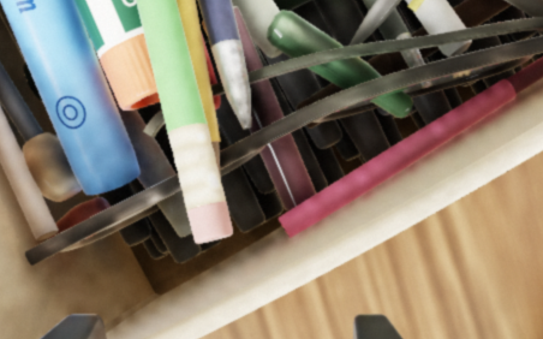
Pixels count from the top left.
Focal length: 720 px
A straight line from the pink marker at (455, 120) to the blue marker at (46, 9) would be 4.3 inches long.
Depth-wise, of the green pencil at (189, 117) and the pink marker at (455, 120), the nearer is the green pencil.
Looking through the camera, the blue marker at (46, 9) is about 7.0 inches away.
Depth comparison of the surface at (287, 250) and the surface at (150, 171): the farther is the surface at (150, 171).
